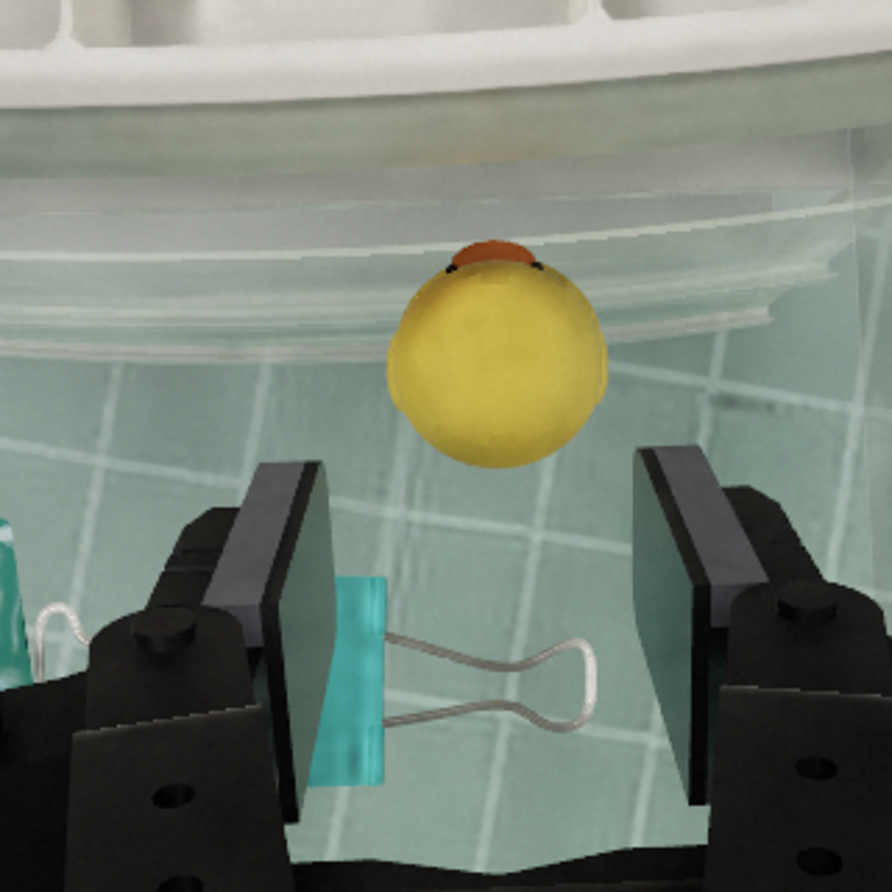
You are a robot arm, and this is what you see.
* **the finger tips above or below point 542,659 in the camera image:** above
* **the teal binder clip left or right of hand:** left
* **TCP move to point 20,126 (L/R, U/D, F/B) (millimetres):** left by 53, up by 42 and forward by 29
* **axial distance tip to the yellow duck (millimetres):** 63
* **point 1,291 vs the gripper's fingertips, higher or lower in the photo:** higher
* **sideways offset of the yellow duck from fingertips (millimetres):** right by 4
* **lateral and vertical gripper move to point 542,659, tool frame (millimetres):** right by 11 and down by 52
